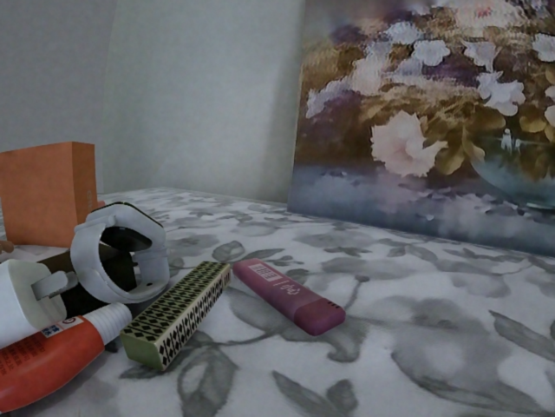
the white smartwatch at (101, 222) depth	9.9 centimetres
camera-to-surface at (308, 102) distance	34.9 centimetres
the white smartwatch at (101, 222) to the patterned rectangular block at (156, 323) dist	5.0 centimetres
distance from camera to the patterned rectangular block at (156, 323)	8.8 centimetres
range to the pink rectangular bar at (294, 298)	12.0 centimetres
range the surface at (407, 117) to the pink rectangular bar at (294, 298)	24.1 centimetres
